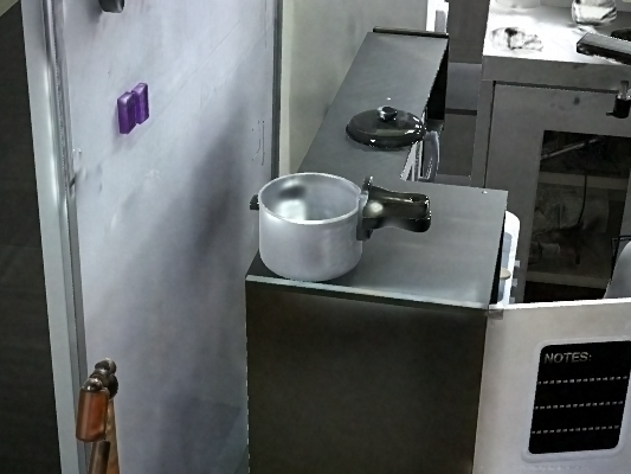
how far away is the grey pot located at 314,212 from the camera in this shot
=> 153 cm
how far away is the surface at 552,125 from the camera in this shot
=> 262 cm
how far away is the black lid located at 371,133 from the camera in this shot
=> 178 cm
